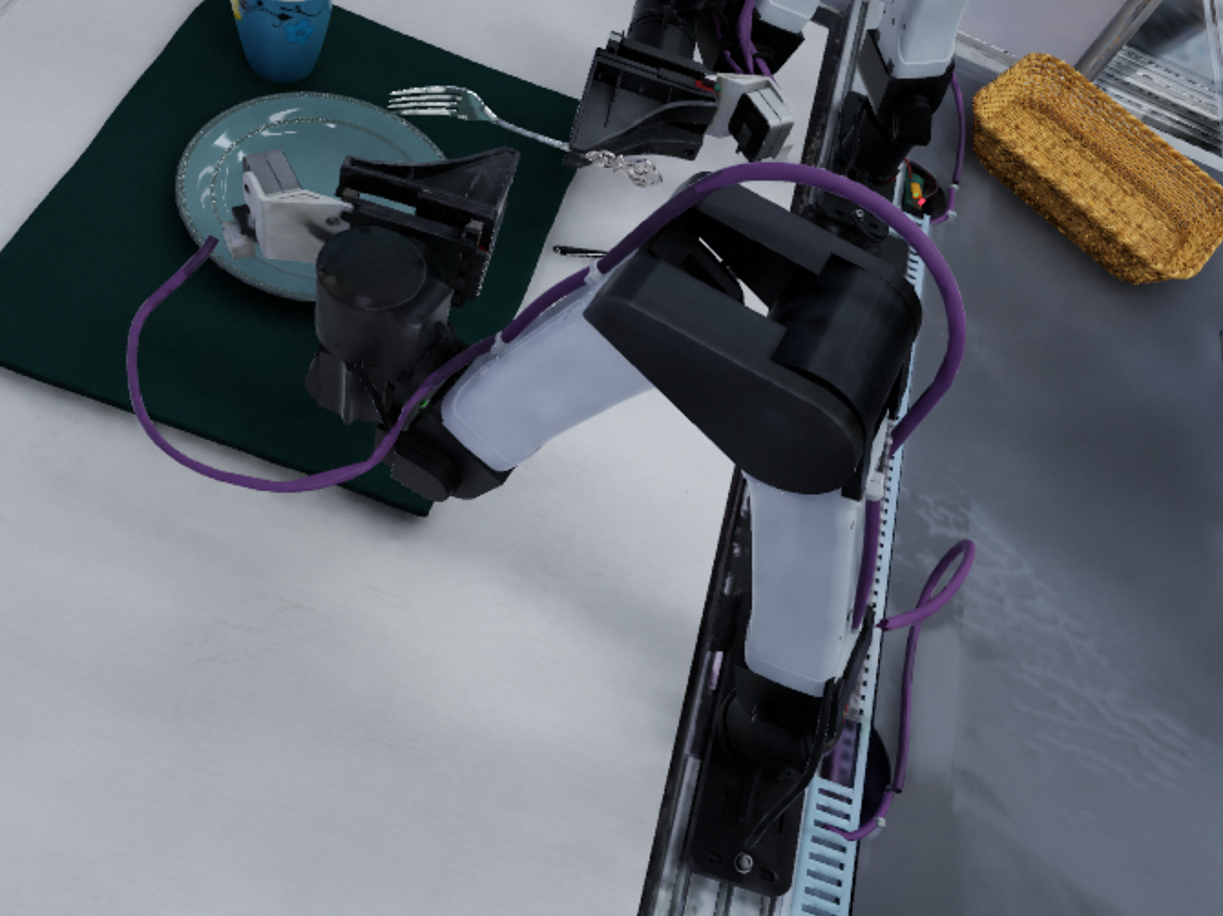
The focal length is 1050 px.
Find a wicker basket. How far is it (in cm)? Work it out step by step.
Pixel: (1074, 205)
Opposite edges: (985, 85), (1206, 261)
Span in the image = √((1206 − 985)² + (261 − 85)²) = 283 px
Physical span ≈ 30.0 cm
Distance from the camera = focal length × physical span ÷ span in the image = 1050 × 30.0 ÷ 283 = 111.3 cm
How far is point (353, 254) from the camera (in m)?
0.556
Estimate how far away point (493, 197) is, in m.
0.690
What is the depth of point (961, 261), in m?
1.068
